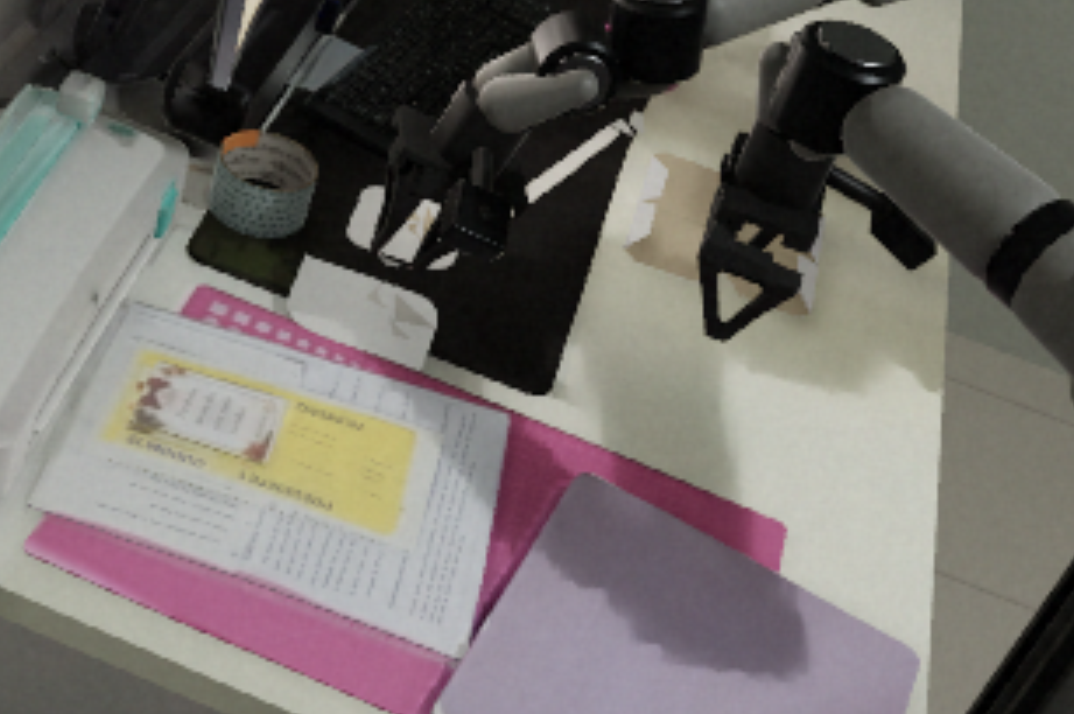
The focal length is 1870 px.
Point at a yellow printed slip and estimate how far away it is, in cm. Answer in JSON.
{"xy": [313, 453], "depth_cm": 123.2}
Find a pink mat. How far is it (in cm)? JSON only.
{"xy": [148, 582], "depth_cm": 111.4}
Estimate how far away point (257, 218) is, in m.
1.40
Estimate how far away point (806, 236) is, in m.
1.19
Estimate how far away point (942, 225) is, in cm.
101.3
